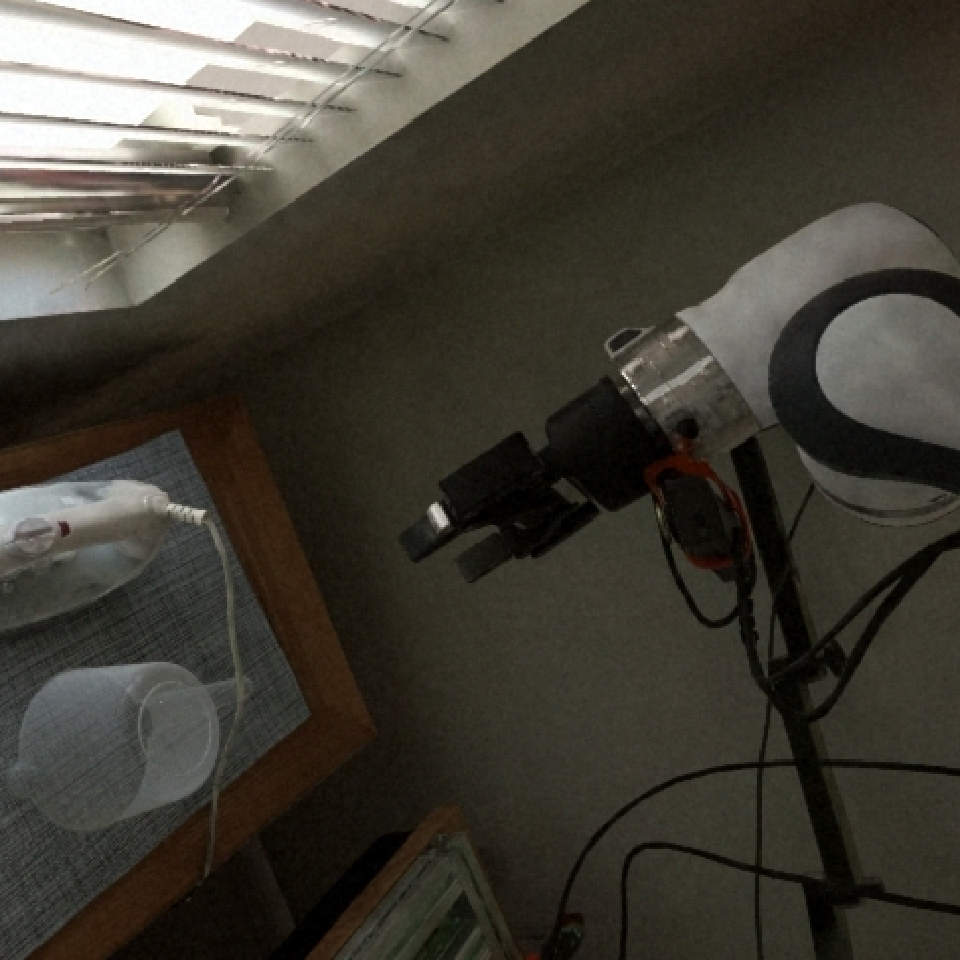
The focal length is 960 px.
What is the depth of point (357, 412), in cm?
133.6
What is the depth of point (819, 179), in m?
0.954
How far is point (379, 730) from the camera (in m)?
1.440
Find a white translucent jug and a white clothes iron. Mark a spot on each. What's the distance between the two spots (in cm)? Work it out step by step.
White translucent jug: at (82, 722), depth ≈ 72.7 cm
White clothes iron: at (55, 527), depth ≈ 70.1 cm
Difference in the image plane ≈ 15.0 cm
Depth difference = 72.7 - 70.1 = 2.6 cm
Distance = √(difference in the image plane² + depth difference²) = √(15.0² + 2.6²) = 15.2 cm
